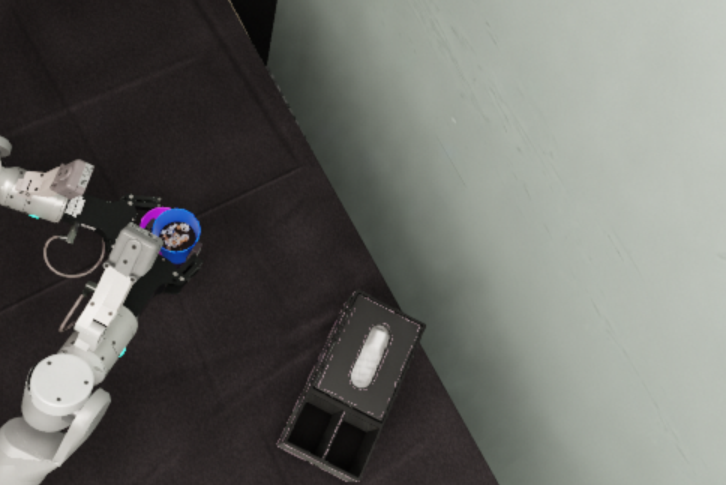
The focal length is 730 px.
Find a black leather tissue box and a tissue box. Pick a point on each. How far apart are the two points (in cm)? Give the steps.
Black leather tissue box: pixel (342, 434), depth ~ 118.3 cm
Tissue box: pixel (369, 400), depth ~ 112.1 cm
Gap in the image plane ~ 8.4 cm
Depth gap = 118.3 - 112.1 = 6.2 cm
Straight-line distance = sqrt(gap in the image plane**2 + depth gap**2) = sqrt(8.4**2 + 6.2**2) = 10.4 cm
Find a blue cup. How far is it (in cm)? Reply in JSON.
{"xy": [173, 212], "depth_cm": 97.0}
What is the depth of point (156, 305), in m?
1.20
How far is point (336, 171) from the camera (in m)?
2.07
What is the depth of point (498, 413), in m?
1.72
